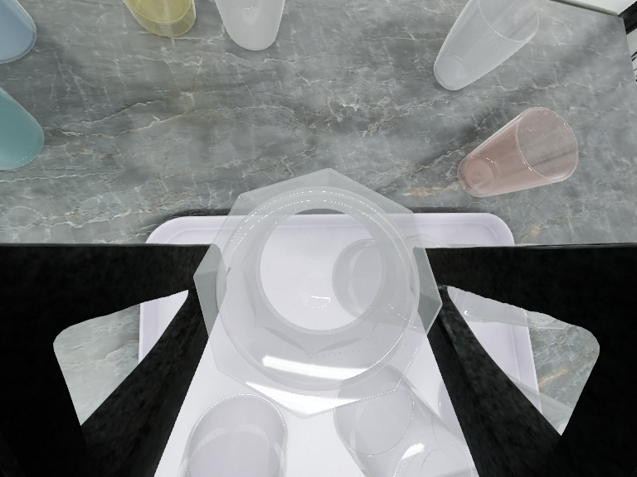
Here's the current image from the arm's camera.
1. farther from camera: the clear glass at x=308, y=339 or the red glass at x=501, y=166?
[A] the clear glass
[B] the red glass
B
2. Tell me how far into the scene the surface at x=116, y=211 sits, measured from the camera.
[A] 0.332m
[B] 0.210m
B
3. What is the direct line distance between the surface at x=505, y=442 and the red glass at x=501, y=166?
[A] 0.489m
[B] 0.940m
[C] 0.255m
C
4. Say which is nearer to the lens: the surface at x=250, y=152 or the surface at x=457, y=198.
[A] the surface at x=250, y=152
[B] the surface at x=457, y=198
A
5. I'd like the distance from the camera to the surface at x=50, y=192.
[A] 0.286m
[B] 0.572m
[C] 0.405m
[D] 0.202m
D
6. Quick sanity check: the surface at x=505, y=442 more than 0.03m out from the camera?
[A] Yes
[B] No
A
